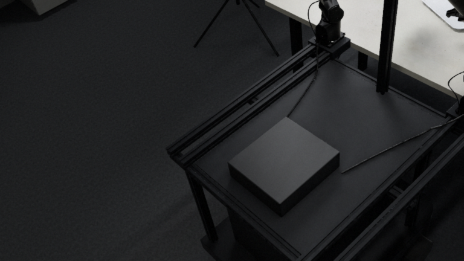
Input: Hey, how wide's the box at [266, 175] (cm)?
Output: 27
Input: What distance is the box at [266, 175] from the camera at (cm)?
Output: 149
